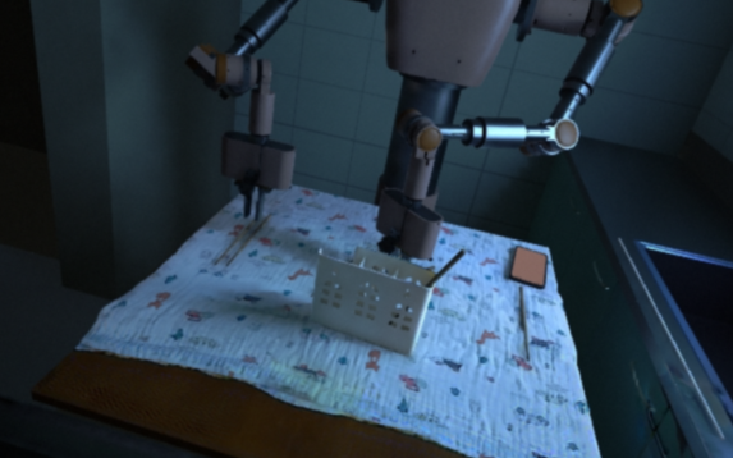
The nearer to the camera, of point (276, 8) and the white utensil holder near (326, 305), is the white utensil holder near (326, 305).
The depth of point (617, 8) is 118 cm.
The z-distance from the camera to point (406, 32) is 125 cm.
Looking at point (395, 50) and point (411, 228), what sits nearer the lens is point (411, 228).
From the look of it, point (472, 26) is 122 cm from the camera.
Relative to the camera, the smartphone near (528, 270) sits at a depth of 121 cm.
From the lens, point (578, 95) is about 113 cm away.
